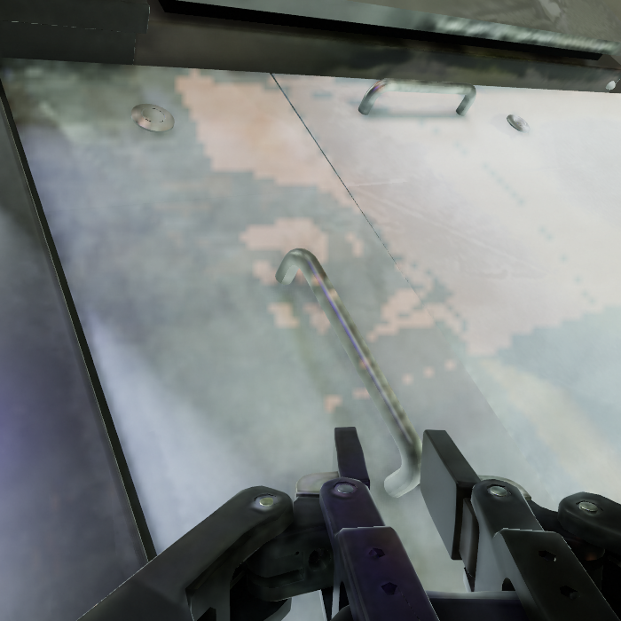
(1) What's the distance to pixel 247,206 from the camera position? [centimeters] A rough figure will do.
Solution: About 26 cm
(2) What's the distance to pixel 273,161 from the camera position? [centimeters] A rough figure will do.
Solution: About 29 cm
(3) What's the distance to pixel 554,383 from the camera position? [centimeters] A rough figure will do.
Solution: About 27 cm
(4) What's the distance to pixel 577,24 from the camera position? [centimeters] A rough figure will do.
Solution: About 50 cm
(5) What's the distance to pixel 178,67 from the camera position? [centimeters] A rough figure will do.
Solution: About 31 cm
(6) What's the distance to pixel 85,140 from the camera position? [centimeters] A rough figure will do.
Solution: About 25 cm
